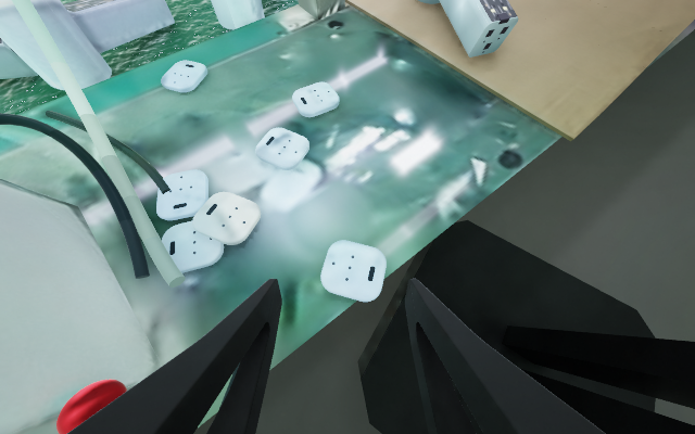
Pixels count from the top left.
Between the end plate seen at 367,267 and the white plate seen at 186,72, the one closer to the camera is the end plate.
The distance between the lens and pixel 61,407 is 0.07 m.
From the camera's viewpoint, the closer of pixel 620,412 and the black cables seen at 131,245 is the black cables seen at 131,245.
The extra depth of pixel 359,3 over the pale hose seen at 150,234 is 0.11 m.
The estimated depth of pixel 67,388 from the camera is 0.08 m.
